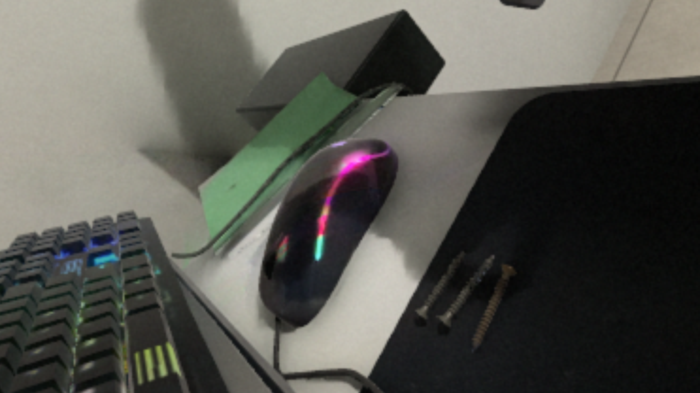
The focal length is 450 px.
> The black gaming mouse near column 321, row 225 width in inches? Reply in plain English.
The physical width of the black gaming mouse near column 321, row 225 comes out to 2.3 inches.
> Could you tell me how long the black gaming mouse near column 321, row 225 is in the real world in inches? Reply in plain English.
The estimated length of the black gaming mouse near column 321, row 225 is 5.0 inches.
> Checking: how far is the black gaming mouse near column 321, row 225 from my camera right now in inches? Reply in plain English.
From the look of it, the black gaming mouse near column 321, row 225 is 10.8 inches from the camera.
